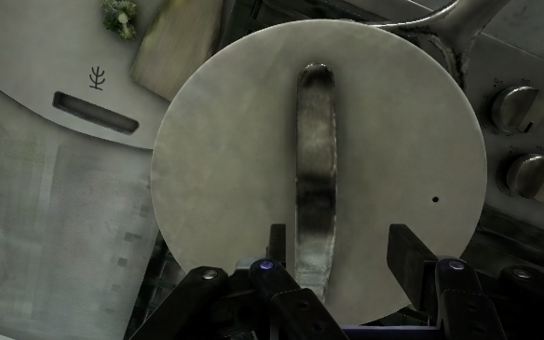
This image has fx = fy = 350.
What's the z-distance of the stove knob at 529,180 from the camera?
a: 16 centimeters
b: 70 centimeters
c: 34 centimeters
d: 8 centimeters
c
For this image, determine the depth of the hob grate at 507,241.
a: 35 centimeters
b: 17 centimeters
a
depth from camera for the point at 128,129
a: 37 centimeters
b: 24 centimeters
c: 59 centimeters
a
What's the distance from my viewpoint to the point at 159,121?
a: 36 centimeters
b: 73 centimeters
a
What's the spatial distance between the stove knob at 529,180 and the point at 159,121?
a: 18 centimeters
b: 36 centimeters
b
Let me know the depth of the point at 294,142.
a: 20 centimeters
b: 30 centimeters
a
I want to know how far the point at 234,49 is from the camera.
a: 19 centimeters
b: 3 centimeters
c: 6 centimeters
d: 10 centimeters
a
